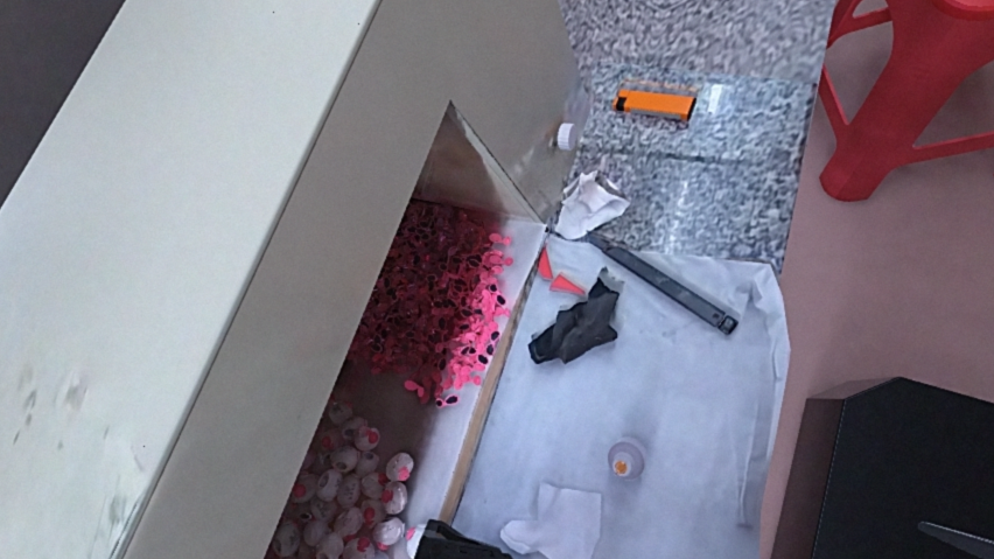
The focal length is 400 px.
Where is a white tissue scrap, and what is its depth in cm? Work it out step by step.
Position in the image: (565, 518)
Edges: (544, 554), (574, 490)
Span in pixels = sqrt((574 - 544)^2 + (554 - 490)^2) = 71 px
Real span ≈ 5.6 cm
Depth = focal length * real span / span in pixels = 400 * 5.6 / 71 = 31.5 cm
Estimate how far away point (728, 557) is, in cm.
29.2
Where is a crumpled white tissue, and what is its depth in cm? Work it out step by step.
Position in the image: (580, 217)
Edges: (561, 235), (604, 190)
Span in pixels = sqrt((604 - 561)^2 + (235 - 190)^2) = 62 px
Real span ≈ 6.3 cm
Depth = focal length * real span / span in pixels = 400 * 6.3 / 62 = 40.6 cm
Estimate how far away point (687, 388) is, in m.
0.33
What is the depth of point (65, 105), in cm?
27.8
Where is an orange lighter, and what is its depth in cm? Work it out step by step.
Position in the image: (651, 106)
Edges: (614, 99), (693, 109)
Span in pixels = sqrt((693 - 614)^2 + (109 - 99)^2) = 80 px
Real span ≈ 8.0 cm
Depth = focal length * real span / span in pixels = 400 * 8.0 / 80 = 40.0 cm
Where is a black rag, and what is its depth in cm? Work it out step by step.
Position in the image: (590, 321)
Edges: (545, 361), (618, 297)
Span in pixels = sqrt((618 - 545)^2 + (361 - 297)^2) = 97 px
Real span ≈ 8.9 cm
Depth = focal length * real span / span in pixels = 400 * 8.9 / 97 = 36.7 cm
